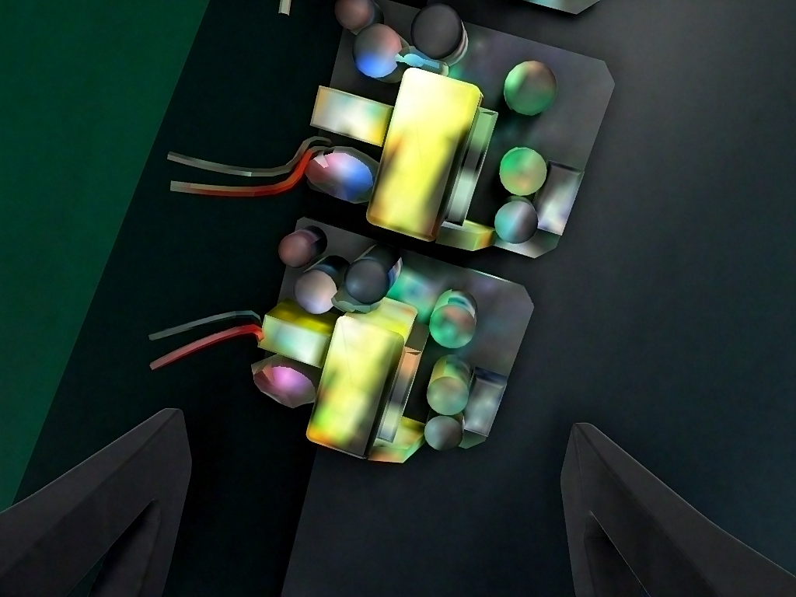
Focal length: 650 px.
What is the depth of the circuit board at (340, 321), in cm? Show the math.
Real span ≈ 3.4 cm
Opposite edges: (312, 408), (369, 236)
Span in the image = √((369 − 312)² + (408 − 236)²) = 181 px
Distance = focal length × real span / span in the image = 650 × 3.4 / 181 = 12.2 cm
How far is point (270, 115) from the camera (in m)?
0.128
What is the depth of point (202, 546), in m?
0.157
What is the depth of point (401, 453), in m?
0.117
